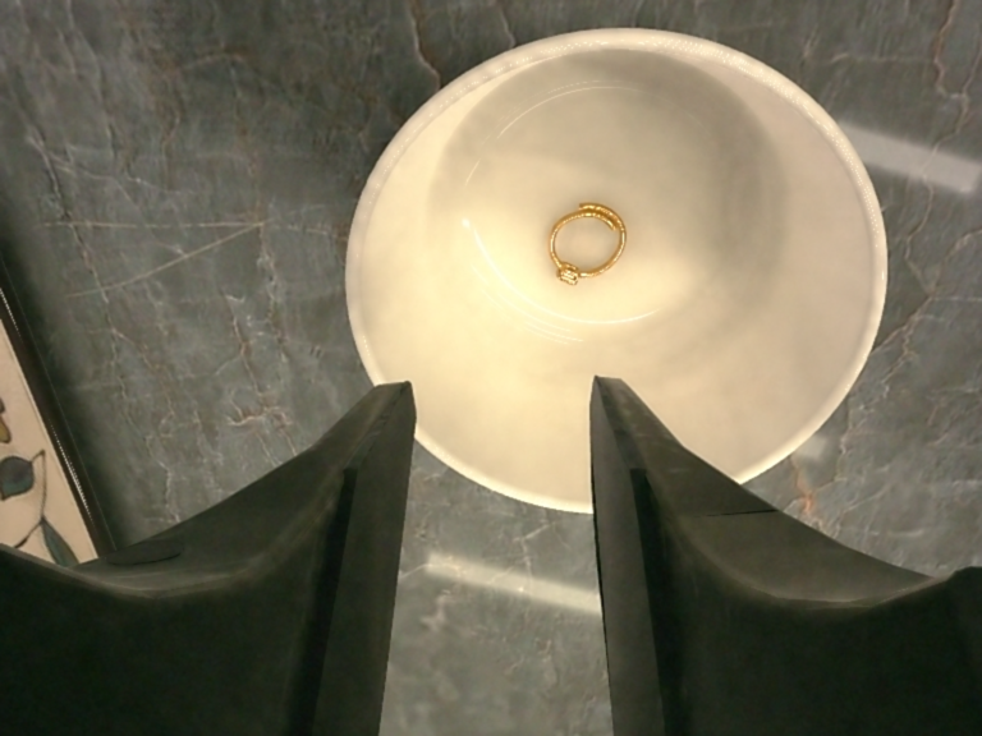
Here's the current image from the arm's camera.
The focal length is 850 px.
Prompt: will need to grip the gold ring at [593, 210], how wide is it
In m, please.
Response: About 0.022 meters.

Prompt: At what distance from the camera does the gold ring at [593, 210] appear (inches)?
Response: About 9.2 inches from the camera.

